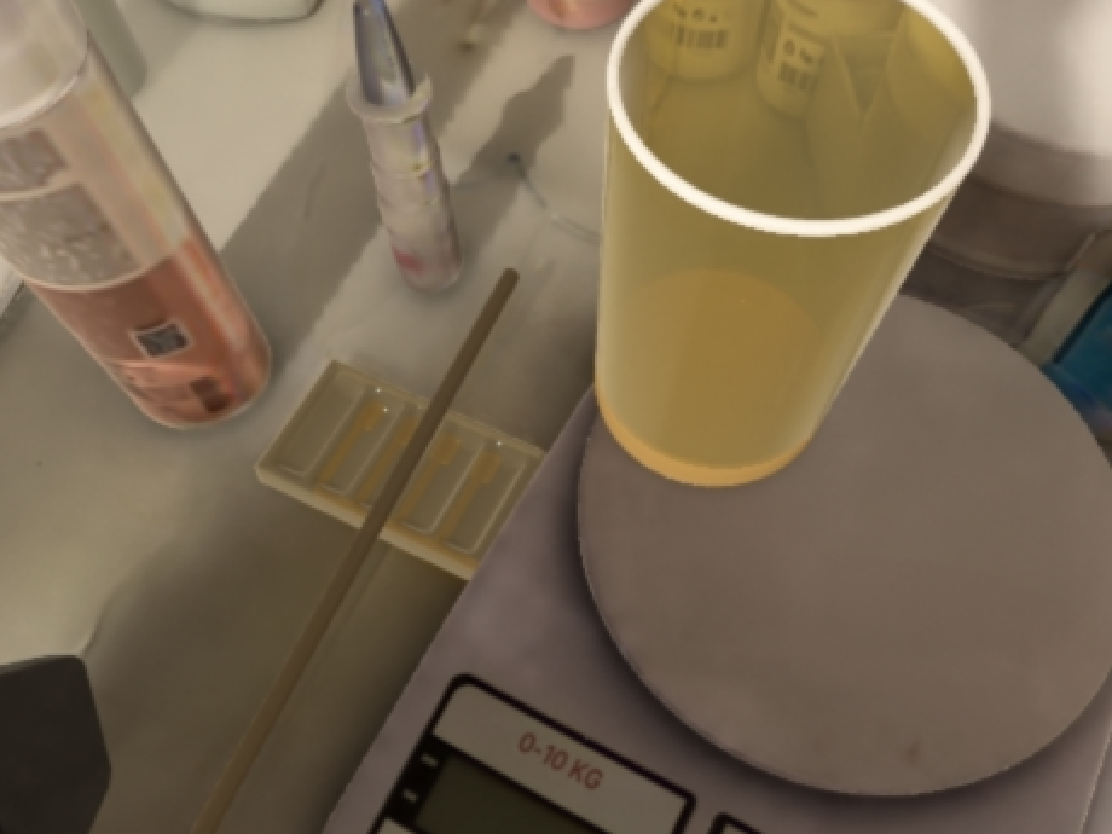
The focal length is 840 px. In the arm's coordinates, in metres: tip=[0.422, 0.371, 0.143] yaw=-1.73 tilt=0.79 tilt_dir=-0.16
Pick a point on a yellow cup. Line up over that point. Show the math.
Yellow cup: at (786, 221)
Spot straight below the gripper: (595, 821)
Offset right in the picture ~ 0.029 m
Offset up in the picture ~ 0.084 m
Picture right, in the arm's axes = (cos(yaw), sin(yaw)) = (cos(-1.73), sin(-1.73)) = (-0.159, -0.987)
Picture up, in the arm's axes = (-sin(yaw), cos(yaw)) = (0.987, -0.159)
Move = offset right * picture right + offset up * picture up = 0.029 * (-0.159, -0.987) + 0.084 * (0.987, -0.159) = (0.078, -0.042) m
Goal = tip + move = (0.422, 0.371) + (0.078, -0.042) = (0.500, 0.329) m
Distance to move = sqrt(0.078**2 + (-0.042)**2) = 0.089 m
Already lined up (within 0.02 m)? 0.089 >= 0.02, so no
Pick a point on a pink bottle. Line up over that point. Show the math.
Pink bottle: at (51, 192)
Spot straight below the gripper: (595, 821)
Offset right in the picture ~ -0.121 m
Offset up in the picture ~ 0.127 m
Picture right, in the arm's axes = (cos(yaw), sin(yaw)) = (cos(-1.73), sin(-1.73)) = (-0.159, -0.987)
Picture up, in the arm's axes = (-sin(yaw), cos(yaw)) = (0.987, -0.159)
Move = offset right * picture right + offset up * picture up = -0.121 * (-0.159, -0.987) + 0.127 * (0.987, -0.159) = (0.145, 0.099) m
Goal = tip + move = (0.422, 0.371) + (0.145, 0.099) = (0.567, 0.470) m
Distance to move = sqrt(0.145**2 + 0.099**2) = 0.176 m
Already lined up (within 0.02 m)? 0.176 >= 0.02, so no
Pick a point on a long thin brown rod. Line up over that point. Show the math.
Long thin brown rod: at (387, 501)
Spot straight below the gripper: (595, 821)
Offset right in the picture ~ -0.061 m
Offset up in the picture ~ 0.091 m
Picture right, in the arm's axes = (cos(yaw), sin(yaw)) = (cos(-1.73), sin(-1.73)) = (-0.159, -0.987)
Picture up, in the arm's axes = (-sin(yaw), cos(yaw)) = (0.987, -0.159)
Move = offset right * picture right + offset up * picture up = -0.061 * (-0.159, -0.987) + 0.091 * (0.987, -0.159) = (0.100, 0.046) m
Goal = tip + move = (0.422, 0.371) + (0.100, 0.046) = (0.522, 0.417) m
Distance to move = sqrt(0.100**2 + 0.046**2) = 0.110 m
Already lined up (within 0.02 m)? 0.110 >= 0.02, so no
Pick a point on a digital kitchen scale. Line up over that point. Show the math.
Digital kitchen scale: at (796, 823)
Spot straight below the gripper: (595, 821)
Offset right in the picture ~ 0.050 m
Offset up in the picture ~ 0.000 m
Picture right, in the arm's axes = (cos(yaw), sin(yaw)) = (cos(-1.73), sin(-1.73)) = (-0.159, -0.987)
Picture up, in the arm's axes = (-sin(yaw), cos(yaw)) = (0.987, -0.159)
Move = offset right * picture right + offset up * picture up = 0.050 * (-0.159, -0.987) + 0.000 * (0.987, -0.159) = (-0.008, -0.049) m
Goal = tip + move = (0.422, 0.371) + (-0.008, -0.049) = (0.414, 0.322) m
Distance to move = sqrt((-0.008)**2 + (-0.049)**2) = 0.050 m
Already lined up (within 0.02 m)? 0.050 >= 0.02, so no
